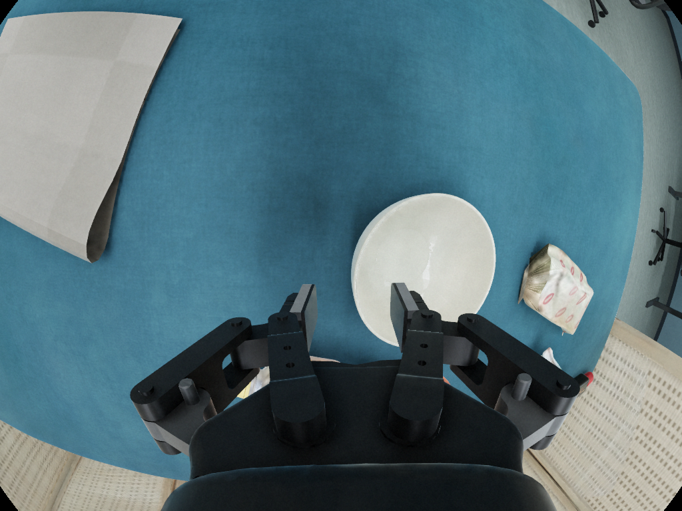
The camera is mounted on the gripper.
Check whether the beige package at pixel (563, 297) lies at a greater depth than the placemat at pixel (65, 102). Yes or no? yes
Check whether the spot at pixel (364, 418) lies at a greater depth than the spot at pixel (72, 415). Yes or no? no
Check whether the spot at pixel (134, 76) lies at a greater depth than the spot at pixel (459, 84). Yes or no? no
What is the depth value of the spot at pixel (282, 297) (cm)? Somewhere near 23.7 centimeters.
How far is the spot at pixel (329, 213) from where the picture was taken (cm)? Approximately 22.7 centimeters.
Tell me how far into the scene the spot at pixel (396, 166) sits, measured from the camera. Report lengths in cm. Depth: 22.7 centimeters.
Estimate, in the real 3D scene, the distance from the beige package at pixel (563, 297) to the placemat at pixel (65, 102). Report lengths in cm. approx 56.8 centimeters
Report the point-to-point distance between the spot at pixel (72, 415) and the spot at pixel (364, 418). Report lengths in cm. Roughly 44.8 centimeters.
